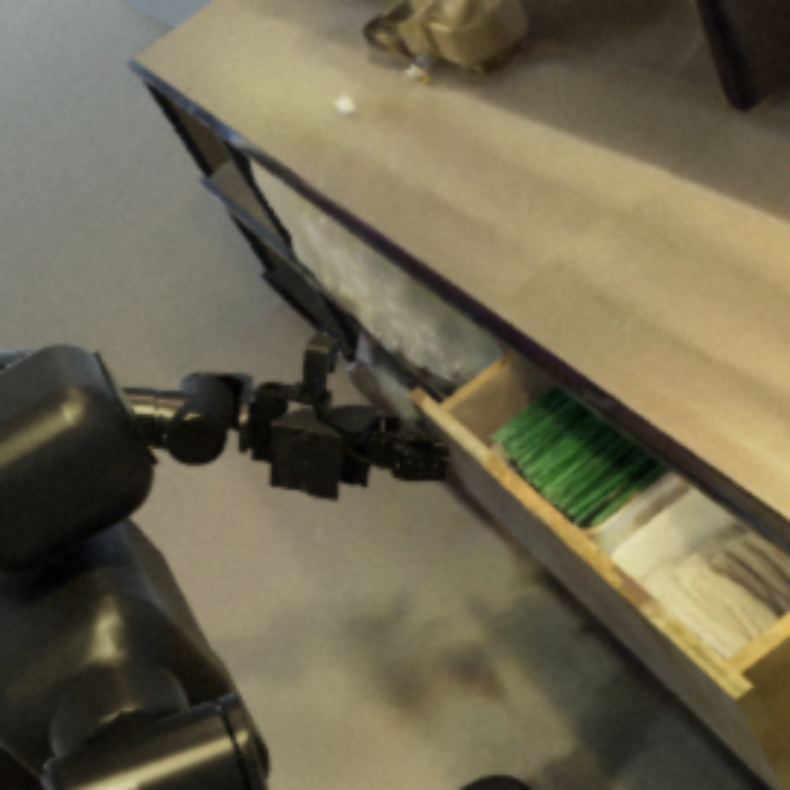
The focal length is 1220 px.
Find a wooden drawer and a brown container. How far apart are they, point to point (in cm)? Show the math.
Wooden drawer: pixel (753, 709), depth ≈ 100.1 cm
Brown container: pixel (473, 42), depth ≈ 185.9 cm
Difference in the image plane ≈ 82.0 cm
Depth difference = 185.9 - 100.1 = 85.8 cm
Total distance = √(difference in the image plane² + depth difference²) = √(82.0² + 85.8²) = 118.7 cm
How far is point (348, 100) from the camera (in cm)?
210.4
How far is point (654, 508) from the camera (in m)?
1.314
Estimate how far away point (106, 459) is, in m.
0.874
